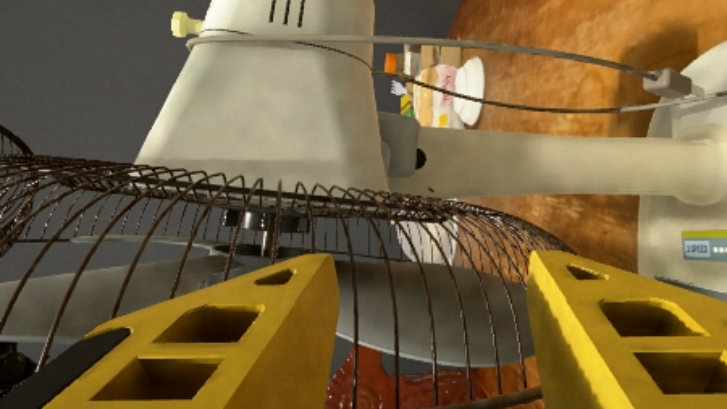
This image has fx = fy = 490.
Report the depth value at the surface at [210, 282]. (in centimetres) 31.4 cm.
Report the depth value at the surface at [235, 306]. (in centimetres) 7.7 cm.
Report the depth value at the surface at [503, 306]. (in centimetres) 29.2 cm.
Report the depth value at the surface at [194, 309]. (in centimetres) 7.7 cm.
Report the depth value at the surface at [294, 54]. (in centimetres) 28.3 cm.
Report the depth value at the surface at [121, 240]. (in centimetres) 39.5 cm.
